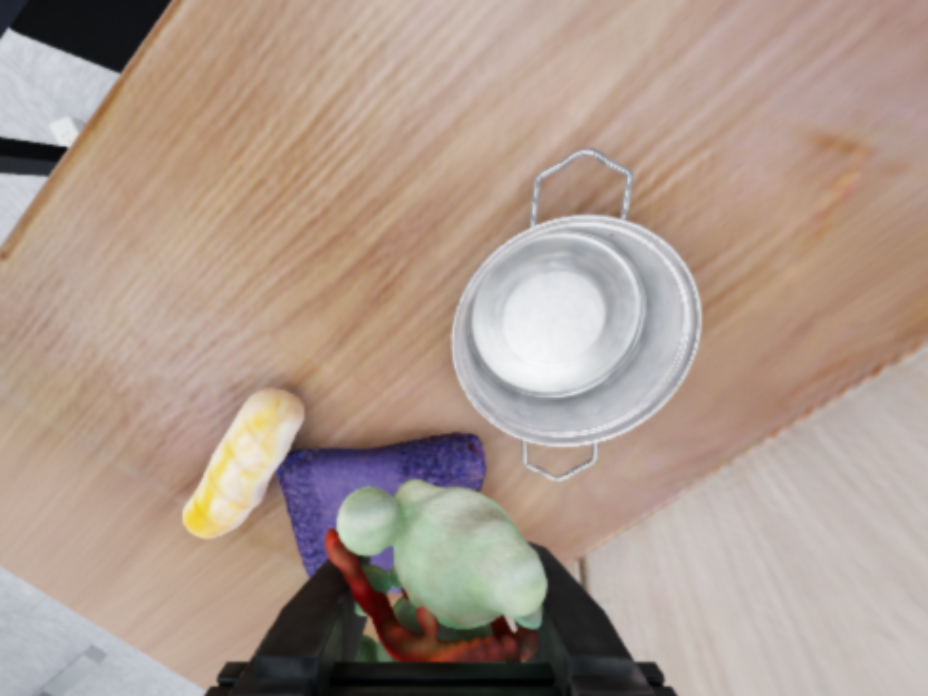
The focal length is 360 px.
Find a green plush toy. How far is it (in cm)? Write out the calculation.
Position in the image: (468, 588)
Edges: (340, 570), (543, 570)
Size in the image = 543 - 340 = 203 px
True size ≈ 5.2 cm
Distance = focal length · true size / size in the image = 360 · 5.2 / 203 = 9.2 cm
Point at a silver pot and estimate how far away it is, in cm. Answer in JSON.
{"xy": [544, 354], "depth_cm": 17.9}
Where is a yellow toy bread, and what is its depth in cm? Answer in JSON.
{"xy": [263, 430], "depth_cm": 16.9}
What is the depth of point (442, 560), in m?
0.088
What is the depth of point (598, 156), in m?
0.131
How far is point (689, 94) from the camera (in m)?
0.147
